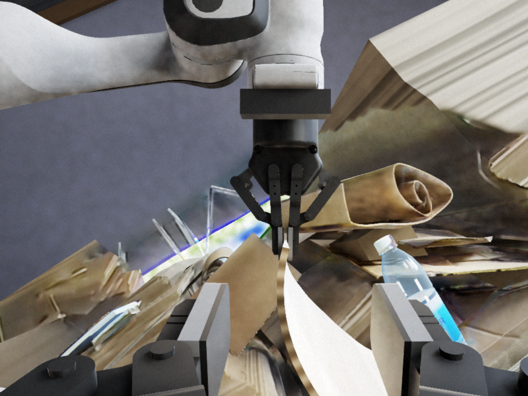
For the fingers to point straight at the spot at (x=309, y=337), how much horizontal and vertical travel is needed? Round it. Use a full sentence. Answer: Centering the claw on the spot at (x=309, y=337) means moving it 1 cm right and 7 cm down.
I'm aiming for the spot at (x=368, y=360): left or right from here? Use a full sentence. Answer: From the hand's current position, the spot at (x=368, y=360) is to the right.
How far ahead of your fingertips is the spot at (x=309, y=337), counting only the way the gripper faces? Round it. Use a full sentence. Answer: Projected onto the approach axis, the distance from the fingertips to the spot at (x=309, y=337) comes to 11 cm.
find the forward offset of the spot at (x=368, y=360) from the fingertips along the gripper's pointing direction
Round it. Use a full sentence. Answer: The along-axis distance from the fingertips to the spot at (x=368, y=360) works out to 28 cm.
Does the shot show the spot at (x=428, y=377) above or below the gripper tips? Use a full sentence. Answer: The spot at (x=428, y=377) appears below the gripper tips in the shot.
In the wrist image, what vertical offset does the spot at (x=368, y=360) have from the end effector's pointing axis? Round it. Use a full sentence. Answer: In tool coordinates, the vertical delta from the gripper's pointing axis to the spot at (x=368, y=360) is 18 cm down.
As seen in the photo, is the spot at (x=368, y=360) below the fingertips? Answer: Yes.
